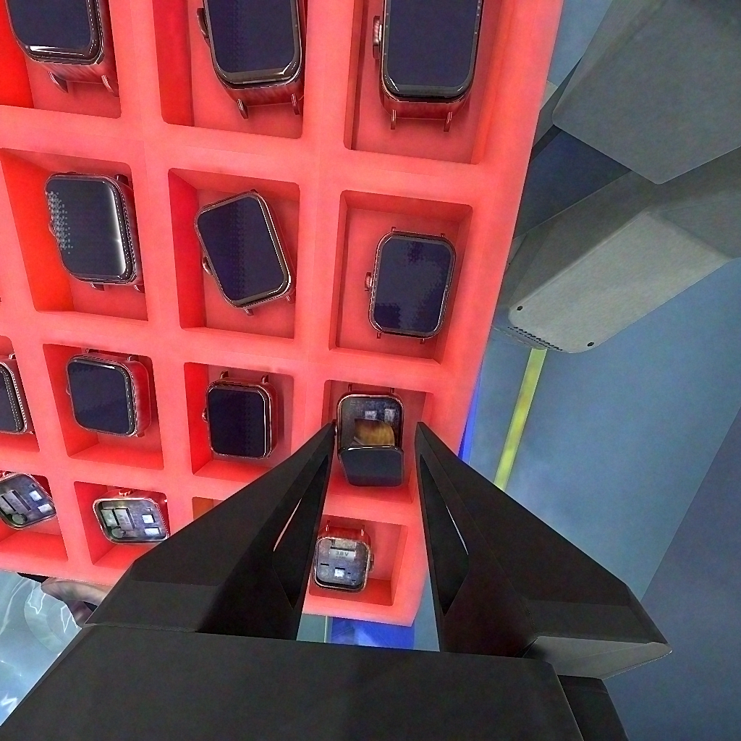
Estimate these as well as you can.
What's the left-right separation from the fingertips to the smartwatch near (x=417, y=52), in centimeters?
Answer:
1.3 cm to the right
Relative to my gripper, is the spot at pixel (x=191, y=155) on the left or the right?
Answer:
Left
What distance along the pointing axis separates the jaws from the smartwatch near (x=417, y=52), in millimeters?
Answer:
42 mm
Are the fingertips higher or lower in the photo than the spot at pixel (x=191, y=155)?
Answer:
Lower
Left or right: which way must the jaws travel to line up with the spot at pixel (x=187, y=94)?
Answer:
Left
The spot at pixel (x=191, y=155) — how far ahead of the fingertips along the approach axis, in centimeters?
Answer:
3.3 cm
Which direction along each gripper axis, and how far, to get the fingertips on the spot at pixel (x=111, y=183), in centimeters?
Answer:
11.3 cm to the left; 10.5 cm up; 3.3 cm forward
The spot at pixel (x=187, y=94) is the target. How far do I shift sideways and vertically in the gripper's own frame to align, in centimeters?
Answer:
8.3 cm to the left; 13.8 cm up
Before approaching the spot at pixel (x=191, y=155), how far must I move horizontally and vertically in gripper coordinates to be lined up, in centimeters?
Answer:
7.5 cm to the left; 11.3 cm up
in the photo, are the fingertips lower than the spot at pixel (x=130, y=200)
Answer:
Yes
